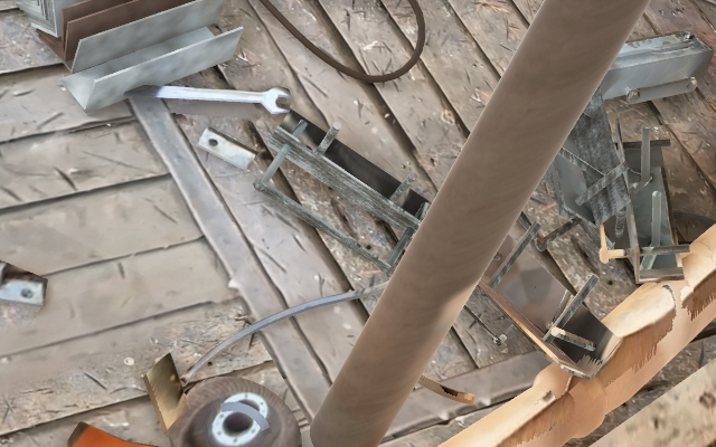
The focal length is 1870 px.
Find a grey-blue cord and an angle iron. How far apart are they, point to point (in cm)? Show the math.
Grey-blue cord: pixel (205, 361), depth ≈ 160.1 cm
Angle iron: pixel (125, 68), depth ≈ 178.7 cm
Gap in the image plane ≈ 28.2 cm
Depth gap = 178.7 − 160.1 = 18.6 cm
Straight-line distance = √(gap in the image plane² + depth gap²) = √(28.2² + 18.6²) = 33.8 cm
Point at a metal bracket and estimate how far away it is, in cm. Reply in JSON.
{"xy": [310, 151], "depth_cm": 173.7}
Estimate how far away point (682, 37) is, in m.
2.039
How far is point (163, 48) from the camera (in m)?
1.819
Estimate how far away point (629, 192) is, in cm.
177.2
